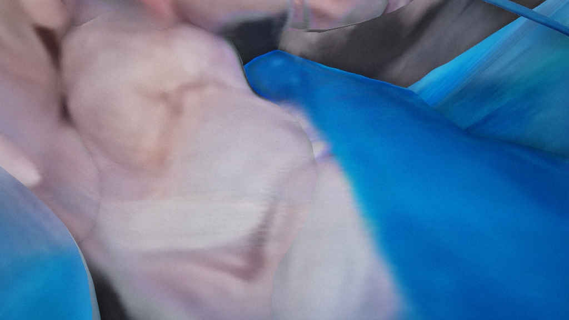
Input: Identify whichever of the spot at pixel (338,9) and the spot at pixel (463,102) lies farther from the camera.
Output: the spot at pixel (338,9)
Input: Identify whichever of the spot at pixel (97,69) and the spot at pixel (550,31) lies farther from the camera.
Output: the spot at pixel (97,69)
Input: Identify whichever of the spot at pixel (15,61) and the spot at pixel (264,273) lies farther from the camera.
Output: the spot at pixel (15,61)
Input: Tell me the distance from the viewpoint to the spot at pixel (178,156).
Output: approx. 14.4 cm
